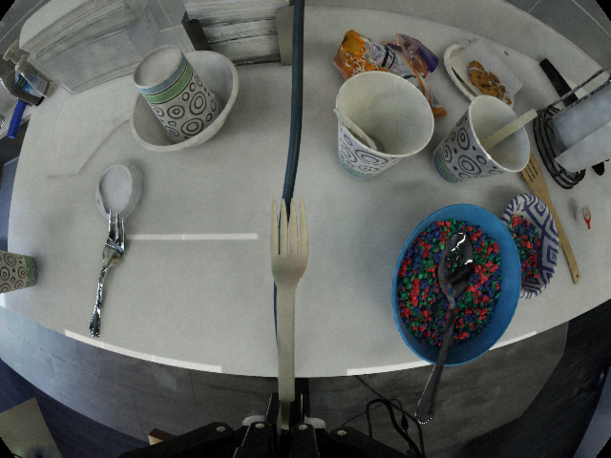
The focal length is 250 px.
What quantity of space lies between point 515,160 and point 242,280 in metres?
0.348

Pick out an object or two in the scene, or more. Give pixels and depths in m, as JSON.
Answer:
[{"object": "fork", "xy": [114, 250], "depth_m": 0.291}, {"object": "blue bowl", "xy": [500, 233], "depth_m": 0.237}, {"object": "metal spoon", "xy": [457, 283], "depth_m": 0.258}, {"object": "beige utensil", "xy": [286, 285], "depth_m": 0.148}]

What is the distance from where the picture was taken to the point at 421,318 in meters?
0.246

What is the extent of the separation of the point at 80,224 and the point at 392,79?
1.556ft

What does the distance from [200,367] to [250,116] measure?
1.111ft

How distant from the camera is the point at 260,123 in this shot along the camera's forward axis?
310mm

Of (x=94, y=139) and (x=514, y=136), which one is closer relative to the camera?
(x=514, y=136)

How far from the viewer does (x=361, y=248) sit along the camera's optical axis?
294 mm

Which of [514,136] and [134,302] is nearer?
[514,136]

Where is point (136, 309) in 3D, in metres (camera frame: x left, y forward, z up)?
(0.233, 0.287, -0.112)

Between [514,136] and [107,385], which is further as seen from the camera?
[107,385]

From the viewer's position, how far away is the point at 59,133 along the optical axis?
12.33 inches

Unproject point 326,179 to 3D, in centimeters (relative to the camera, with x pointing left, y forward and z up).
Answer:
(-2.6, 30.2, 5.9)

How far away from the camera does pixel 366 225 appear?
0.974 ft

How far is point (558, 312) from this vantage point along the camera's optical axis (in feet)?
0.922

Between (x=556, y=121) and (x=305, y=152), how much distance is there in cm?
45.5

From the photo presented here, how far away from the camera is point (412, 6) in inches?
12.14

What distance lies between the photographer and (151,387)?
1.083 m
